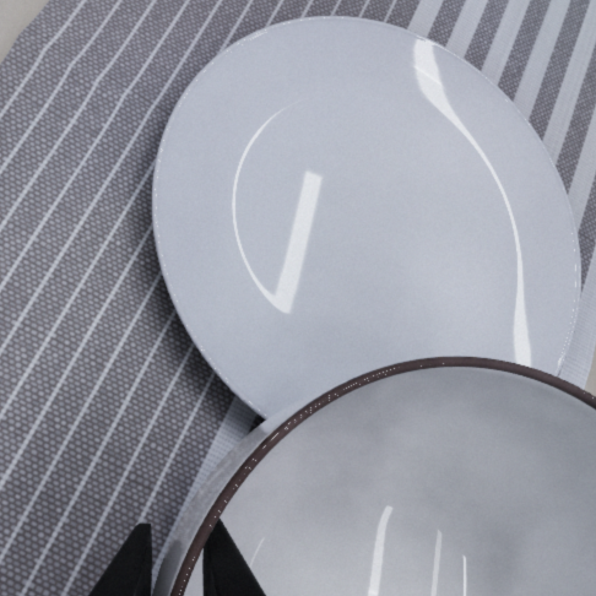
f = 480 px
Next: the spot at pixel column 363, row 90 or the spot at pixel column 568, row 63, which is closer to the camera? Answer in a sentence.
Of the spot at pixel column 363, row 90 and the spot at pixel column 568, row 63, the one in front from the camera's view is the spot at pixel column 363, row 90.
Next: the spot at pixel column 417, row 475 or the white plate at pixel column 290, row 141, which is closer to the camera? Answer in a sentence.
Of the spot at pixel column 417, row 475 and the white plate at pixel column 290, row 141, the one in front from the camera's view is the spot at pixel column 417, row 475.
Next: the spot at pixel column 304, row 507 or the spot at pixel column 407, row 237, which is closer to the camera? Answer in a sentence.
Of the spot at pixel column 304, row 507 and the spot at pixel column 407, row 237, the one in front from the camera's view is the spot at pixel column 304, row 507.
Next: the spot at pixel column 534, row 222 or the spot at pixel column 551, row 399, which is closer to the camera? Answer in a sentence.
Of the spot at pixel column 534, row 222 and the spot at pixel column 551, row 399, the one in front from the camera's view is the spot at pixel column 551, row 399.
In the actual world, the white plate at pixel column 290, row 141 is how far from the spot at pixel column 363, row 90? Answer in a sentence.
Taking depth into account, the white plate at pixel column 290, row 141 and the spot at pixel column 363, row 90 are 5.0 cm apart.
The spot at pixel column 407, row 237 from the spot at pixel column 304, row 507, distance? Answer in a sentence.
Going straight from the spot at pixel column 407, row 237 to the spot at pixel column 304, row 507 covers 14.2 cm.
